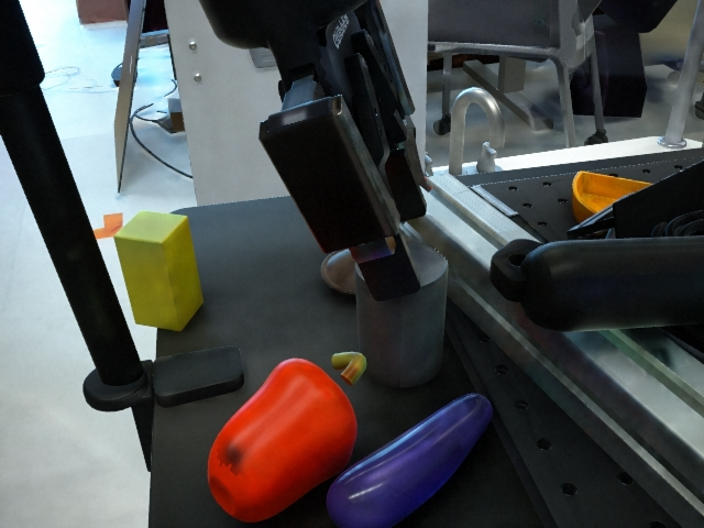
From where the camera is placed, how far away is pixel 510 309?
0.370 m

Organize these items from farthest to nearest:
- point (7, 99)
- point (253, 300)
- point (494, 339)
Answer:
1. point (253, 300)
2. point (494, 339)
3. point (7, 99)

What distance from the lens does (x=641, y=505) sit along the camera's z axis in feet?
1.007

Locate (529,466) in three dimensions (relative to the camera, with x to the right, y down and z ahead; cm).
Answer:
(7.6, 8.6, 32.5)

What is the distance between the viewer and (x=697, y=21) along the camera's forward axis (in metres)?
1.126

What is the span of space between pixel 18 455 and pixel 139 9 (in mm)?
1198

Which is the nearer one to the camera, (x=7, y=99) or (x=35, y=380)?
(x=7, y=99)

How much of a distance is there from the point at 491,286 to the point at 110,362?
19.0 cm

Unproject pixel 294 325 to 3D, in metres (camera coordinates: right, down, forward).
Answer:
(-0.033, 0.035, 0.434)

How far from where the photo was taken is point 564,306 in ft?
1.003

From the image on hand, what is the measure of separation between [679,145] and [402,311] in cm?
102.3

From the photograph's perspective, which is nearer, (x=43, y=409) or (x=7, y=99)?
(x=7, y=99)

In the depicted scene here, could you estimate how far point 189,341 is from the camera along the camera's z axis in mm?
424

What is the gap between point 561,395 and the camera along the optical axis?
34.9 cm

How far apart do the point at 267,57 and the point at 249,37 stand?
47.7cm

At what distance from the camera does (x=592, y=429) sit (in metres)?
0.334

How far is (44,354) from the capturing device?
1552 mm
